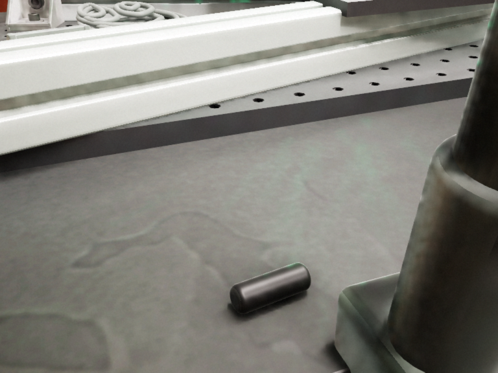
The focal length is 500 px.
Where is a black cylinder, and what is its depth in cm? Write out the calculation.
Position in the image: (262, 295)
Opposite edges: (231, 302), (309, 273)
Size in the image = sqrt((309 - 231)^2 + (302 - 273)^2) = 83 px
Physical size ≈ 2.5 cm
Distance from the camera = focal length * physical size / size in the image = 500 * 2.5 / 83 = 15.1 cm
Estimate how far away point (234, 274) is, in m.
0.164
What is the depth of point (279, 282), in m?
0.148
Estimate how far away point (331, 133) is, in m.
0.267
